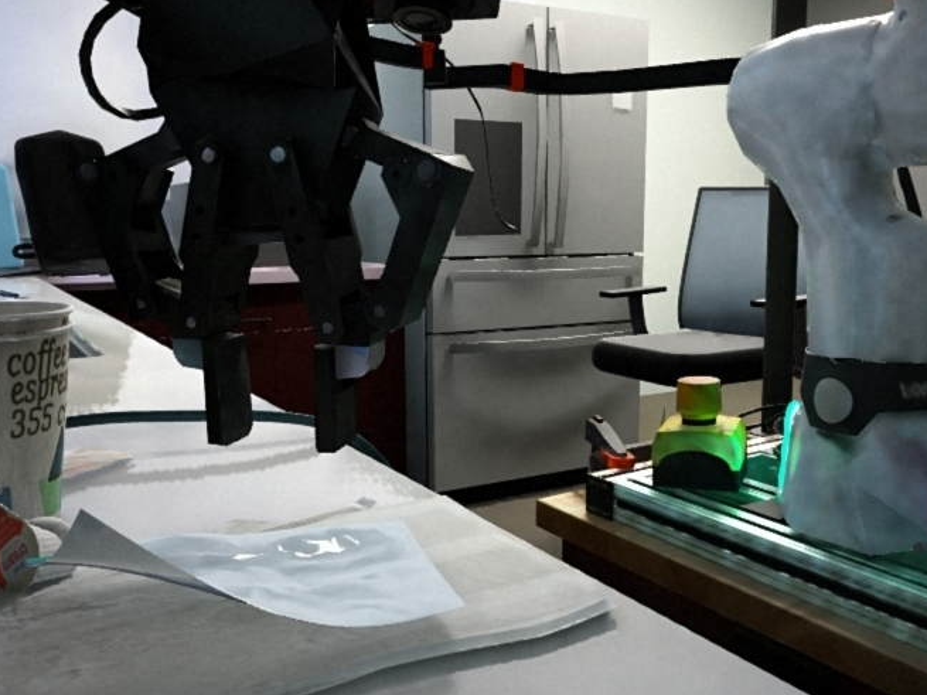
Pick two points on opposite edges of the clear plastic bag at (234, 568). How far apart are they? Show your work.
Physical span ≈ 18.7 cm
Opposite edges: (27, 561), (441, 575)
Span in pixels = √((441 − 27)² + (575 − 561)²) = 414 px
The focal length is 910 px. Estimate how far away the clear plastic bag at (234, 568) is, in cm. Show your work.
Depth = focal length × physical span ÷ span in pixels = 910 × 18.7 ÷ 414 = 41.1 cm
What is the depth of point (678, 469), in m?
0.829
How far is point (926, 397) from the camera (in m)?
0.651
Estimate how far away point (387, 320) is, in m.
0.292
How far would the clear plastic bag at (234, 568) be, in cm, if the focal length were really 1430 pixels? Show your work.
Depth = focal length × physical span ÷ span in pixels = 1430 × 18.7 ÷ 414 = 64.6 cm
